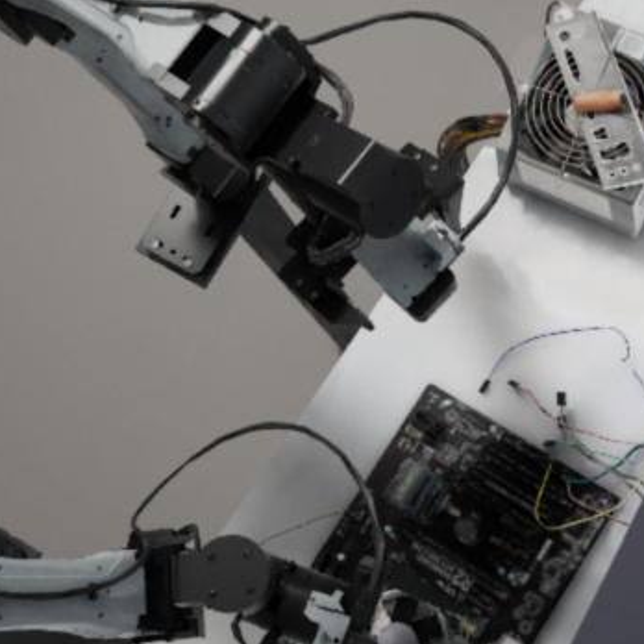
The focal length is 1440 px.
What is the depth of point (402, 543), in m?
1.298
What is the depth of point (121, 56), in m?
0.951
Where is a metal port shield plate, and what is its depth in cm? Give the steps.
Location: (582, 45)
Endpoints: (573, 18), (634, 184)
Size in the image = √((634 - 573)² + (184 - 18)²) = 177 px
Actual size ≈ 16.7 cm
Depth = focal length · actual size / size in the image = 1440 · 16.7 / 177 = 135.9 cm
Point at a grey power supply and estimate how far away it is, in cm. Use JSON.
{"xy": [546, 156], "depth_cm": 134.4}
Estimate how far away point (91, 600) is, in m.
1.047
